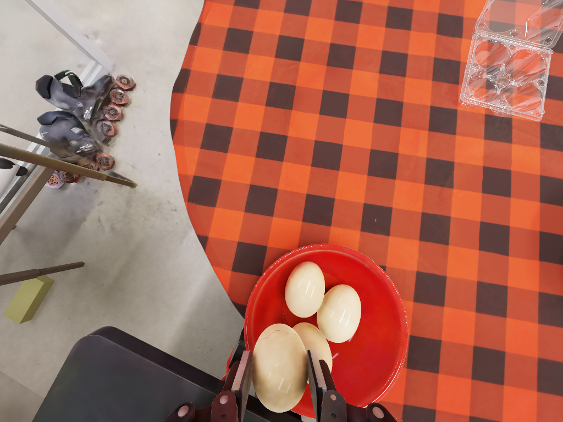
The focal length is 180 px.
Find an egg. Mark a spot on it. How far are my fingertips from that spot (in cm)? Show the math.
Where the fingertips would meet: at (279, 358), depth: about 14.0 cm
Egg: at (281, 368), depth: about 11.7 cm
Ahead = object depth - fingertip depth = 11.7 - 14.0 = -2.3 cm
Right of the fingertips: about 0.1 cm
Down from the fingertips: about -1.3 cm
Straight-line distance = sqrt(ahead^2 + right^2 + down^2) = sqrt((-2.3)^2 + 0.1^2 + (-1.3)^2) = 2.6 cm
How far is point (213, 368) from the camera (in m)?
0.895
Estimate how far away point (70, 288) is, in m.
0.935
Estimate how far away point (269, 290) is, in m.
0.211
